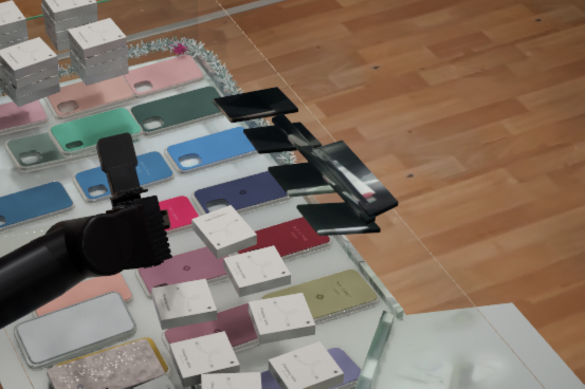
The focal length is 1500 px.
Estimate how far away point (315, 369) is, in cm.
201.7
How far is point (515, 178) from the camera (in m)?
3.91
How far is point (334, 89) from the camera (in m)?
4.22
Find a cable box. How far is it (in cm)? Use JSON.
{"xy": [88, 19], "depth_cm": 263.5}
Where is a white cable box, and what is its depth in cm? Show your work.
Location: (304, 372)
Edges: (277, 381), (334, 361)
Span in pixels = √((334 − 277)² + (381 − 361)²) = 60 px
Physical span ≈ 8.2 cm
Distance from the camera = focal length × physical span / span in pixels = 1500 × 8.2 / 60 = 205.0 cm
